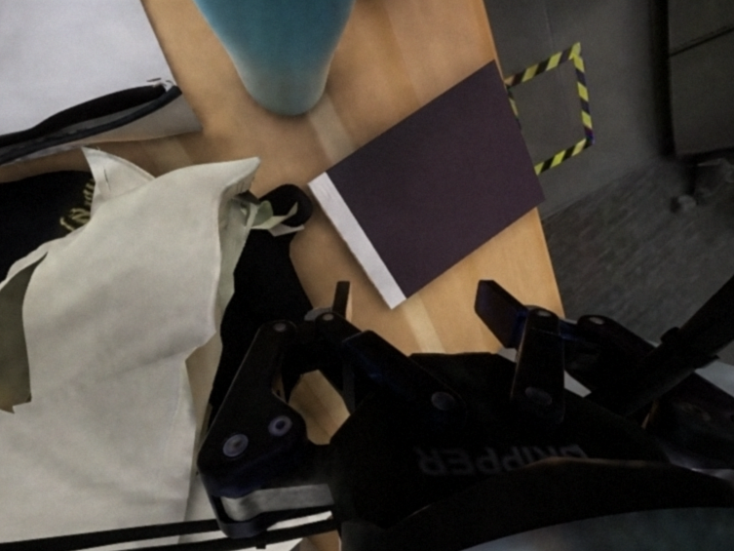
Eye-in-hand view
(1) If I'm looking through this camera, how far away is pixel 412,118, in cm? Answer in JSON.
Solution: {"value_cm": 24.7}
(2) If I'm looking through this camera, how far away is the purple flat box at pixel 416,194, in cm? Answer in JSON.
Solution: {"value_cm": 26.4}
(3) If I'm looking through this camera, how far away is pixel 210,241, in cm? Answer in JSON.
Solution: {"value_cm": 10.6}
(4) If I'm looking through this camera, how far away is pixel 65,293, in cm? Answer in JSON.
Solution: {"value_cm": 10.4}
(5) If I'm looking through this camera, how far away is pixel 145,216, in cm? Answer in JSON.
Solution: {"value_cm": 10.9}
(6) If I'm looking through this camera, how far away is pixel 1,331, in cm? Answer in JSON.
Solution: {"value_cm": 14.3}
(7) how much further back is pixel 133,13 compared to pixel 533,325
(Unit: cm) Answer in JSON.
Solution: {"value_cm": 9.1}
